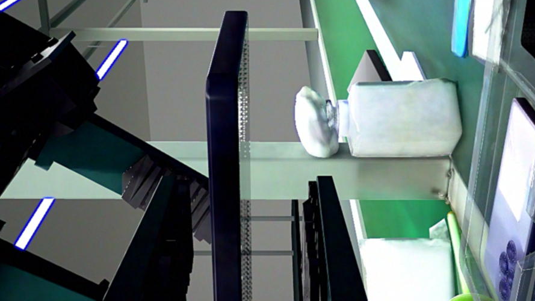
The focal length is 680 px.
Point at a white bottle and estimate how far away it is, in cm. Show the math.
Pixel: (374, 110)
Edge pixels: (327, 122), (460, 116)
Size in the image = √((460 − 327)² + (122 − 116)²) = 133 px
Actual size ≈ 14.0 cm
Distance from the camera = focal length × actual size / size in the image = 680 × 14.0 / 133 = 71.6 cm
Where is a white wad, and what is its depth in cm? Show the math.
Pixel: (314, 141)
Edge pixels: (301, 89), (326, 157)
Size in the image = √((326 − 301)² + (157 − 89)²) = 72 px
Actual size ≈ 7.9 cm
Distance from the camera = focal length × actual size / size in the image = 680 × 7.9 / 72 = 74.6 cm
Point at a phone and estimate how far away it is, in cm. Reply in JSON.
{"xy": [229, 247], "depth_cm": 19.9}
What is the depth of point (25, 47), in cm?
27.2
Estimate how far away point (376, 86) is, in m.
0.731
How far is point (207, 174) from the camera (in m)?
0.750
